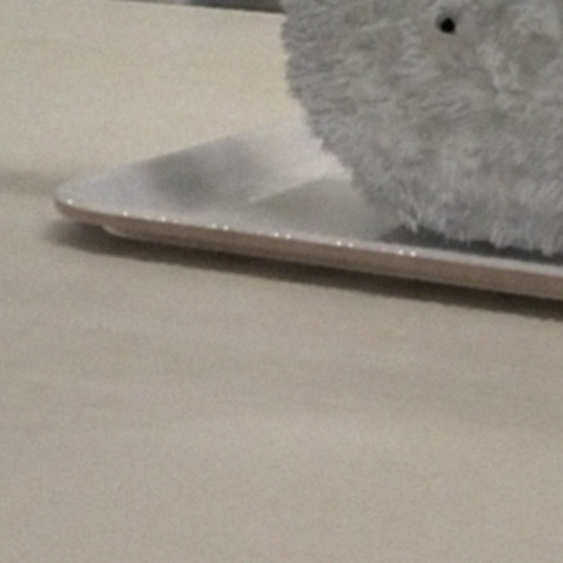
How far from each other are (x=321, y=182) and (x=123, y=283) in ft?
0.435

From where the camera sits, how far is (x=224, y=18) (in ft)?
4.236

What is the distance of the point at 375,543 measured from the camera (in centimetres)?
60.3

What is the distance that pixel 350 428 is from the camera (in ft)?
2.241

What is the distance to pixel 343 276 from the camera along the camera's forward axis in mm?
829

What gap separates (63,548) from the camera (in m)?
0.599

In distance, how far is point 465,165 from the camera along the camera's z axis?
0.825 m

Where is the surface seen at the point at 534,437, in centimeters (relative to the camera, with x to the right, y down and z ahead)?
(5.5, 3.4, 67.8)

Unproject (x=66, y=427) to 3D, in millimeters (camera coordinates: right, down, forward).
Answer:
(-47, 32, 682)

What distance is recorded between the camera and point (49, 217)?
2.948 ft

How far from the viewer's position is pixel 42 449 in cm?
66.5

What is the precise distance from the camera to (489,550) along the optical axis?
23.61 inches

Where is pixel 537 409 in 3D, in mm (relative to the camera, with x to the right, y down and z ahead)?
(57, 29, 700)
